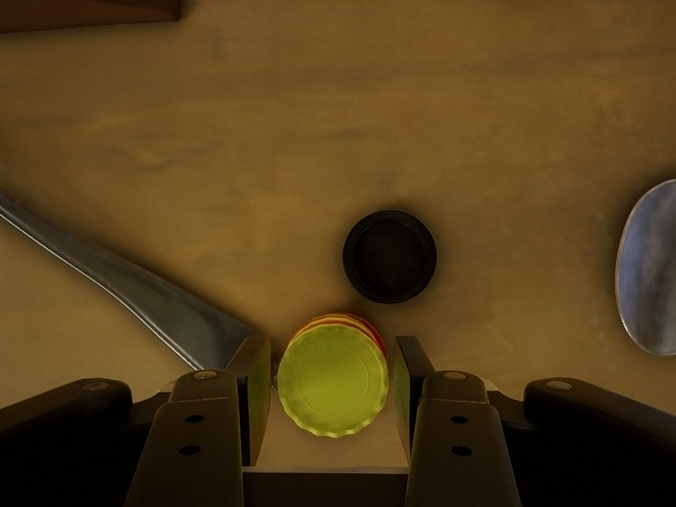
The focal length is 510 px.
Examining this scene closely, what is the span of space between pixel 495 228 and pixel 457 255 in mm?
16

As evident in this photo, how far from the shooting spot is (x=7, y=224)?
180 mm

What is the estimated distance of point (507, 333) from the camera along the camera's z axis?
7.15 inches

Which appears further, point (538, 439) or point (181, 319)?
point (181, 319)

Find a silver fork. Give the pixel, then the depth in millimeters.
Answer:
(206, 337), 178 millimeters

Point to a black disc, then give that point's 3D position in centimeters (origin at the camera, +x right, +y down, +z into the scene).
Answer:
(403, 268), at (2.2, 0.5, 17.6)

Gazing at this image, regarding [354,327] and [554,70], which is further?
[554,70]

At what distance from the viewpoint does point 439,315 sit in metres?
0.181

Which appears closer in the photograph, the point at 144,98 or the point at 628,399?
the point at 628,399

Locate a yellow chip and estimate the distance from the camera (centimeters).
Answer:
[352, 378], 14.8 centimeters

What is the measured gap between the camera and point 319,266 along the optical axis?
181 millimetres

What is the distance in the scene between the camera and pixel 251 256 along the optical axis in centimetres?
18.1

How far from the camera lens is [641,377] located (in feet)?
0.598

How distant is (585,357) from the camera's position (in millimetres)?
182

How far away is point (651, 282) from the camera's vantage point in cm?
17.3

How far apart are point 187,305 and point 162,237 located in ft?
0.085

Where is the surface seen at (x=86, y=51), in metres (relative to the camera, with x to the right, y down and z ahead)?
(-0.087, -0.070, 0.177)

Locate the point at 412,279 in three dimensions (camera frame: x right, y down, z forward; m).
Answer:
(0.026, 0.009, 0.176)

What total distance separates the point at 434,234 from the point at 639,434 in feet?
0.361

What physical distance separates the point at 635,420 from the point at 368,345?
7.8 cm
